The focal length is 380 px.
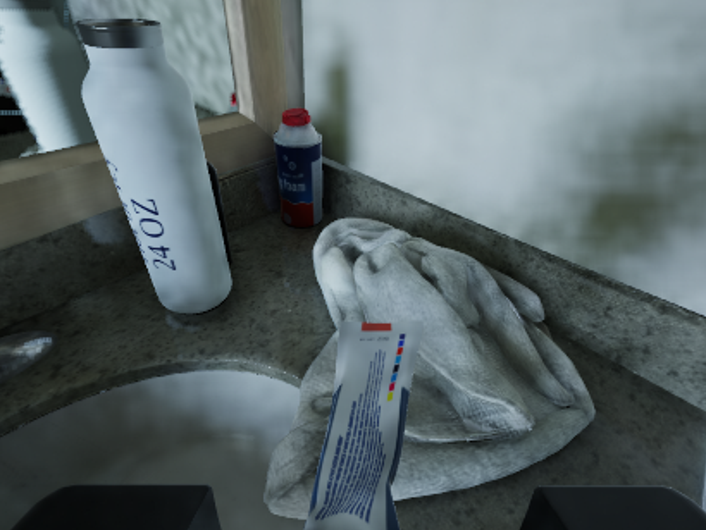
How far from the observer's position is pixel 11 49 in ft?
1.05

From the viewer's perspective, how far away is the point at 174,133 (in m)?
0.30

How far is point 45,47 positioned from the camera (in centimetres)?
33.5

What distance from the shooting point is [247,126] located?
1.597 feet

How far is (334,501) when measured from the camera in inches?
5.37

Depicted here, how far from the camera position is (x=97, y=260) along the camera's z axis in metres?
0.42

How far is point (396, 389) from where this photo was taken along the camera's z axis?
0.19 m

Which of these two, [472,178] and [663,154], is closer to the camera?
[663,154]

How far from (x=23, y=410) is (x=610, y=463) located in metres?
0.48

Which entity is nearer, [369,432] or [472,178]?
[369,432]

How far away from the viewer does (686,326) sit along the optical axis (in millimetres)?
327

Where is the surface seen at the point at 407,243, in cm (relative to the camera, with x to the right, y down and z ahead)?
(5.5, -2.0, 38.0)

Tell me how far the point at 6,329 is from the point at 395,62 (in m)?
0.48

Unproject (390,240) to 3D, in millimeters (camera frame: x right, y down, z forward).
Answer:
(41, -25, 406)

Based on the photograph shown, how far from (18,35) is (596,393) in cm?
57.7

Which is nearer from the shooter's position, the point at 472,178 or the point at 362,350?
the point at 362,350

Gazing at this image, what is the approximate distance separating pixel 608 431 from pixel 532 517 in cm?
35.4
